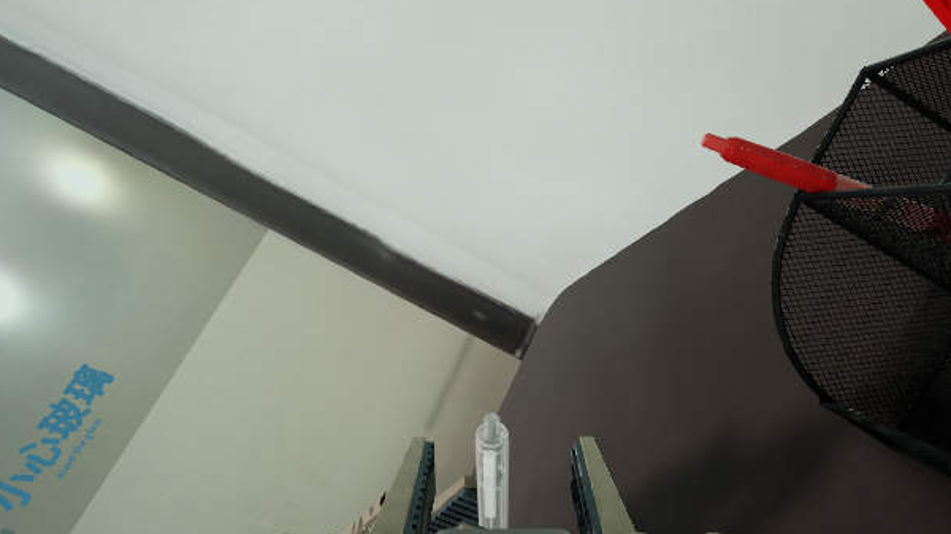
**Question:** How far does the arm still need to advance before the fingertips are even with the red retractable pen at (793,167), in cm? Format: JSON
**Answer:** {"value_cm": 6.1}

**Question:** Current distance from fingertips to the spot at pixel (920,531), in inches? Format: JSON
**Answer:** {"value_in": 6.9}

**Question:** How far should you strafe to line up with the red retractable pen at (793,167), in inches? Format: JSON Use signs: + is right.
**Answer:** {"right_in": 4.5}

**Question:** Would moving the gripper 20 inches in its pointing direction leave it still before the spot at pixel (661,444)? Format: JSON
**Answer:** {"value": false}

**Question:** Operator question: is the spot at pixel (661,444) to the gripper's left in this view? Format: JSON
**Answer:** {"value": false}

